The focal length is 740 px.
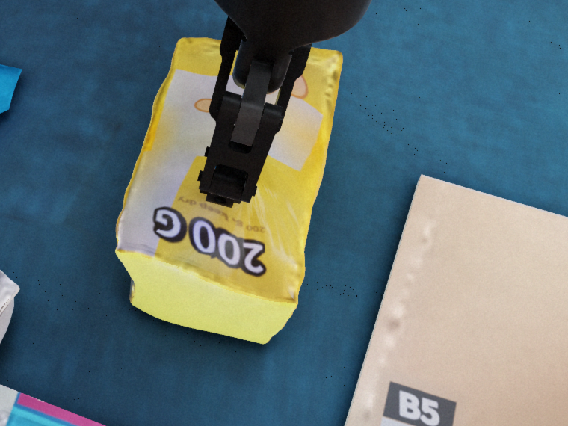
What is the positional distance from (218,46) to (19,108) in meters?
0.148

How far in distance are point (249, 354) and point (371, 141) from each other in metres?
0.172

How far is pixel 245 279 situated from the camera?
37.4 cm

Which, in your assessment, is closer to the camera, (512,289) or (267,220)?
(267,220)

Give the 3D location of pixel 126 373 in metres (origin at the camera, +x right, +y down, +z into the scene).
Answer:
(-0.087, 0.089, 0.409)

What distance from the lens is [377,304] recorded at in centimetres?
44.5

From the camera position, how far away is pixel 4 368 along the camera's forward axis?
0.403m

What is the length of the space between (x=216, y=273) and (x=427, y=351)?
0.441ft

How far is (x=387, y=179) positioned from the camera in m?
0.490

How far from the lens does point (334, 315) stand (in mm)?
438

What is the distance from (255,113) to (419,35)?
300 millimetres

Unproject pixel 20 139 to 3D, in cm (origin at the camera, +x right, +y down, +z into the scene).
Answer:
(-17.1, -4.8, 47.7)

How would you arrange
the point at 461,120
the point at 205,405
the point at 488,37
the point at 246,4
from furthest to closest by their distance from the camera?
the point at 488,37 > the point at 461,120 > the point at 205,405 > the point at 246,4

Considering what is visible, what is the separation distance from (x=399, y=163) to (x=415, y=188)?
0.021 metres

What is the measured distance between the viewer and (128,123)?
49.1cm

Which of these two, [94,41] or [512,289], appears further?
[94,41]

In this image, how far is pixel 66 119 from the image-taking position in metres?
0.488

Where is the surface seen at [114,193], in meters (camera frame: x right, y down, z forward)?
(-0.107, -0.012, 0.464)

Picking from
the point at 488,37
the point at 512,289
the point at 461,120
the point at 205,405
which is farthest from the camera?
the point at 488,37

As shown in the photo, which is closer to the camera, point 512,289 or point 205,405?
point 205,405

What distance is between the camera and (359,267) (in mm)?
456

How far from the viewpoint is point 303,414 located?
408mm

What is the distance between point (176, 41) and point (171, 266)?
22.2cm
